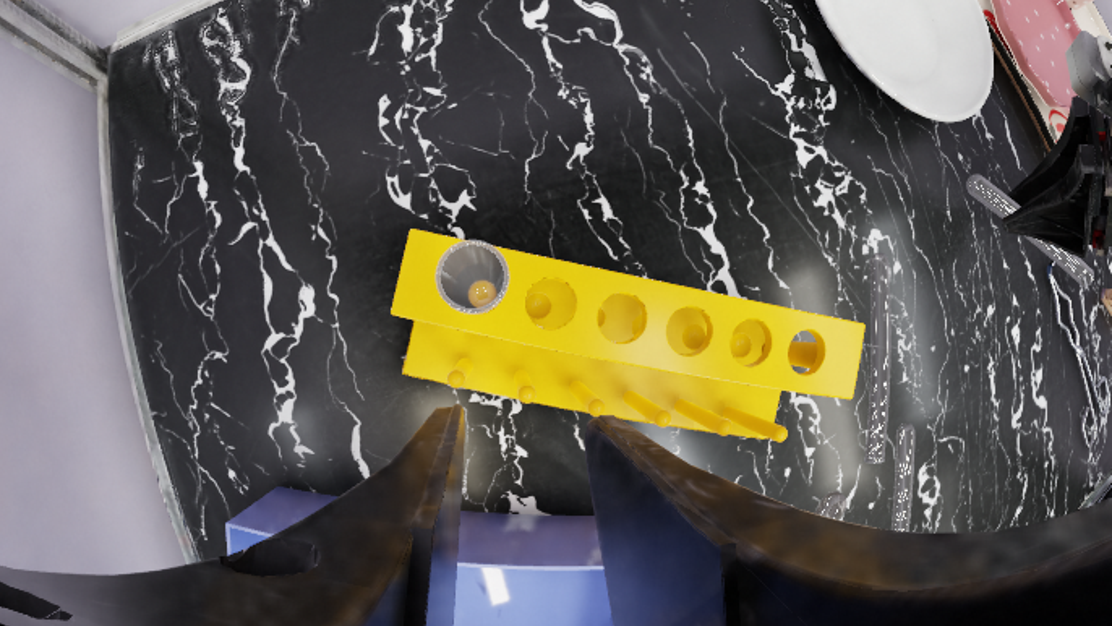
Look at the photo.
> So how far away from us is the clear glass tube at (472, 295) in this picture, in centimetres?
~30.5 centimetres
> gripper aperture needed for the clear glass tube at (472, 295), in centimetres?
~1.9 centimetres
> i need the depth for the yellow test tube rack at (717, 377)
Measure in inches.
~8.7 inches
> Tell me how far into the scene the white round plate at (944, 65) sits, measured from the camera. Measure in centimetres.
~32.5 centimetres
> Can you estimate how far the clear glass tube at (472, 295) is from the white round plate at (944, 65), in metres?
~0.434 metres
